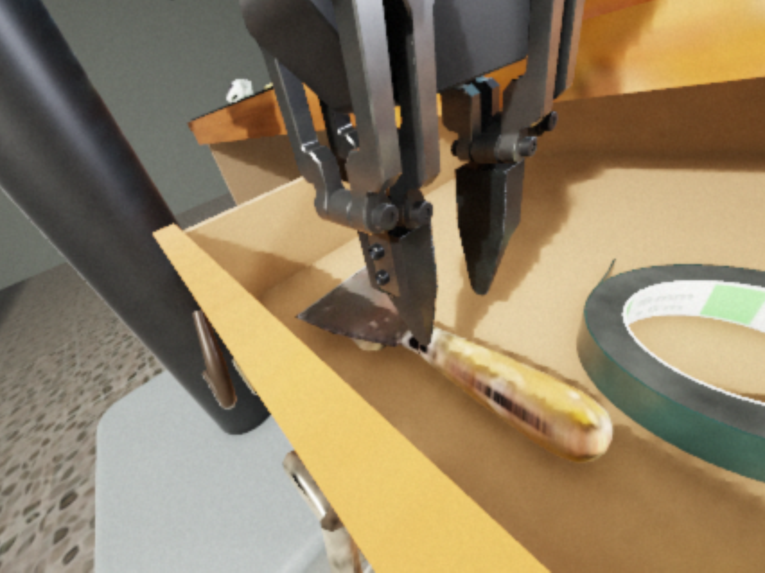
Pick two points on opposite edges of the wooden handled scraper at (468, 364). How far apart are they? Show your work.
Real size ≈ 16.4 cm
Opposite edges: (328, 291), (610, 439)
Size in the image = √((610 − 328)² + (439 − 291)²) = 318 px
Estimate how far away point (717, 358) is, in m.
0.13
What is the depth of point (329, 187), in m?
0.08
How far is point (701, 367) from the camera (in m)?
0.13
